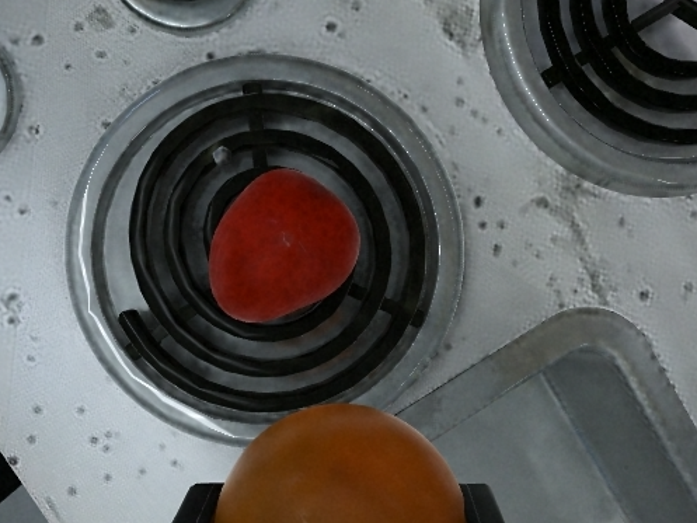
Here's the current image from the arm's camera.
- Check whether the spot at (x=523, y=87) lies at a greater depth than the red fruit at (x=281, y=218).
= Yep
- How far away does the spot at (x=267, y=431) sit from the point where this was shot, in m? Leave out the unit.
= 0.103
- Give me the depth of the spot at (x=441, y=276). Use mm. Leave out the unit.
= 215
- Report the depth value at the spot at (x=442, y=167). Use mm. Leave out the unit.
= 216
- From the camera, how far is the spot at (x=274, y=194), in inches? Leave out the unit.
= 6.7
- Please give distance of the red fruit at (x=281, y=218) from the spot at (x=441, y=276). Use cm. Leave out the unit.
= 7.1
